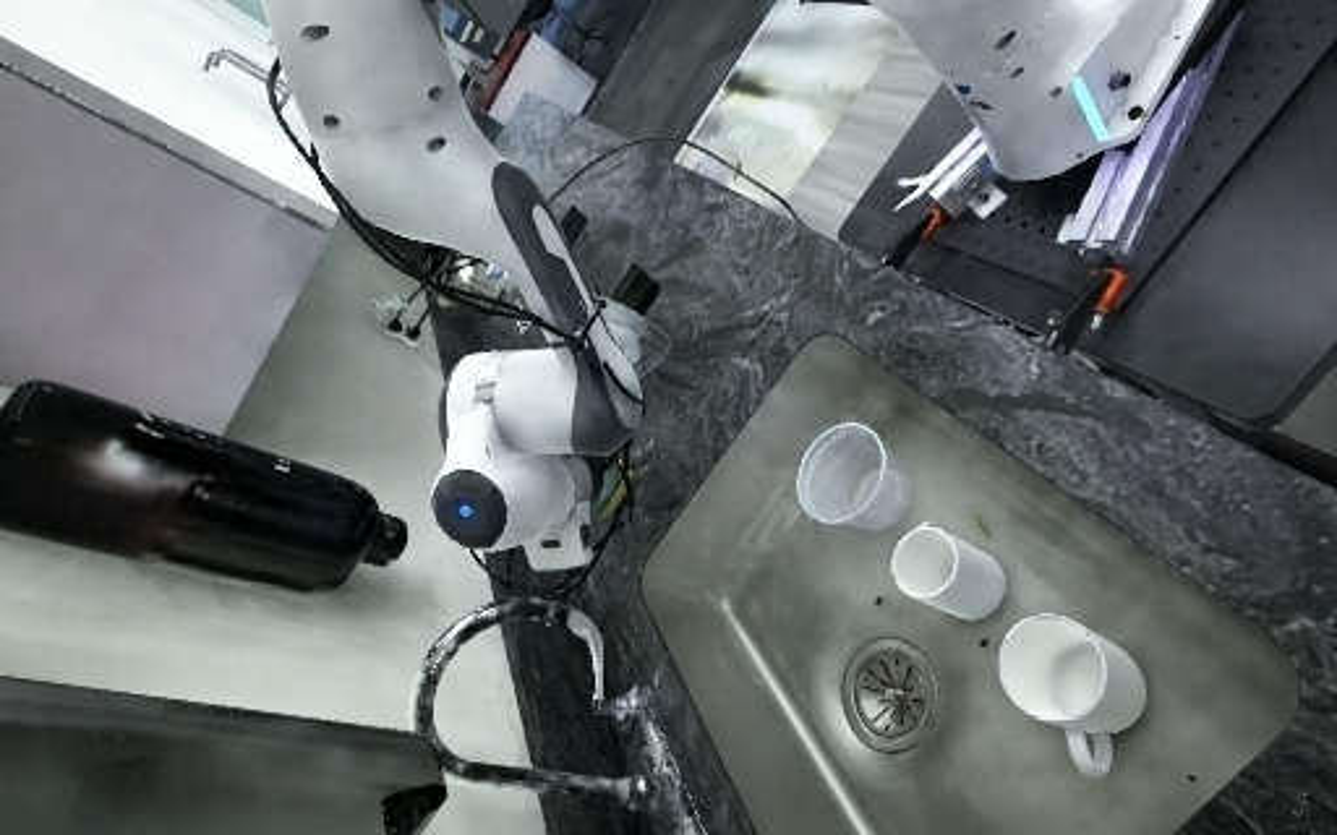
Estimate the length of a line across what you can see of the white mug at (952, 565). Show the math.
True size ≈ 6.6 cm
Edges: (930, 605), (966, 543)
Size in the image = √((966 - 930)² + (605 - 543)²) = 72 px
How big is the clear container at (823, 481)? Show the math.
True size ≈ 12.7 cm
Edges: (812, 443), (892, 524)
Size in the image = √((892 - 812)² + (524 - 443)²) = 114 px
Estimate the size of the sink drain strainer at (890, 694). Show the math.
True size ≈ 7.5 cm
Edges: (854, 694), (923, 694)
Size in the image = 923 - 854 = 69 px
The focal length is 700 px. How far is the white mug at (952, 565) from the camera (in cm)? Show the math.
Depth = focal length × true size / size in the image = 700 × 6.6 / 72 = 64.2 cm
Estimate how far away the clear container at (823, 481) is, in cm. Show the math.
Depth = focal length × true size / size in the image = 700 × 12.7 / 114 = 78.0 cm
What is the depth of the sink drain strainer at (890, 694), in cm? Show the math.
Depth = focal length × true size / size in the image = 700 × 7.5 / 69 = 76.1 cm
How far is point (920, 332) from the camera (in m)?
0.681
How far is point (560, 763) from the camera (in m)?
0.725
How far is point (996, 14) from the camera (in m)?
0.583
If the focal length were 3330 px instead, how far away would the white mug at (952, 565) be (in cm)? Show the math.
Depth = focal length × true size / size in the image = 3330 × 6.6 / 72 = 305.2 cm
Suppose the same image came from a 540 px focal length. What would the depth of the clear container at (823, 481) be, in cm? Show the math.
Depth = focal length × true size / size in the image = 540 × 12.7 / 114 = 60.2 cm
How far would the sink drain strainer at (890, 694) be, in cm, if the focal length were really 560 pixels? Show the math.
Depth = focal length × true size / size in the image = 560 × 7.5 / 69 = 60.9 cm
